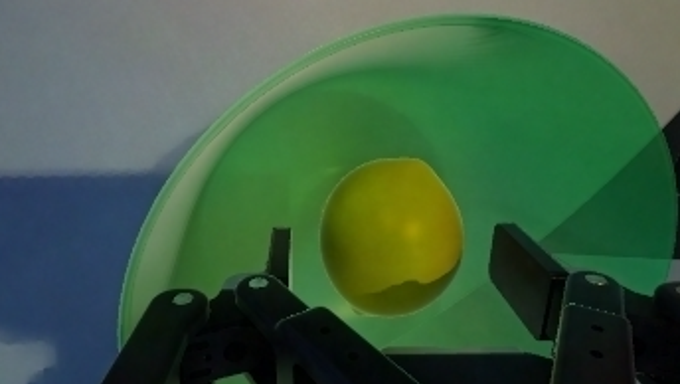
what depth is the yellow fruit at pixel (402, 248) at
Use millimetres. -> about 150 millimetres
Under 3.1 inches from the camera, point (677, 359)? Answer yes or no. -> no
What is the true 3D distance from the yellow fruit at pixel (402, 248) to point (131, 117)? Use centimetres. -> about 10.6 centimetres
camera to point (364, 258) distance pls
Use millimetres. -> about 152 millimetres
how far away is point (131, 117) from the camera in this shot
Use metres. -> about 0.158 metres
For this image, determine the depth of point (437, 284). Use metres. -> about 0.158 metres
